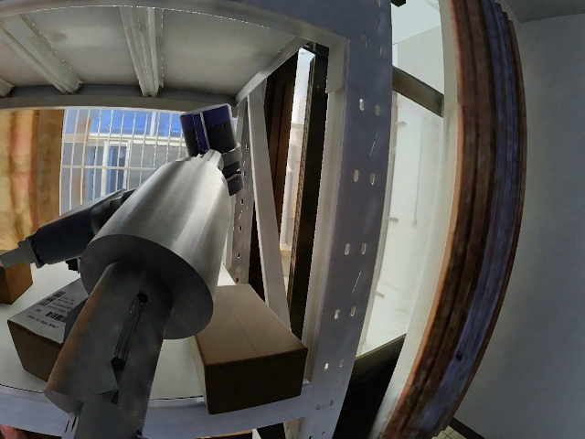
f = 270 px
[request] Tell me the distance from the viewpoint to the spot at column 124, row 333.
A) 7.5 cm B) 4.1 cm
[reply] A)
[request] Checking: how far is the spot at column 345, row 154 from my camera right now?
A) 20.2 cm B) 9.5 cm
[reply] A)
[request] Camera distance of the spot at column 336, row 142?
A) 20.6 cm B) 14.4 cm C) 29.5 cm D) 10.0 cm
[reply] A)
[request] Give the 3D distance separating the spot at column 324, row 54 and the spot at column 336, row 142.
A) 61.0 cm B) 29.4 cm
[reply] A)
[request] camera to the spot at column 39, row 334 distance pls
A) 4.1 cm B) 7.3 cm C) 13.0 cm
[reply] C)
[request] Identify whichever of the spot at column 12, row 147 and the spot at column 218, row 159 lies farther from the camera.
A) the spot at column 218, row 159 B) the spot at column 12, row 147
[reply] B)
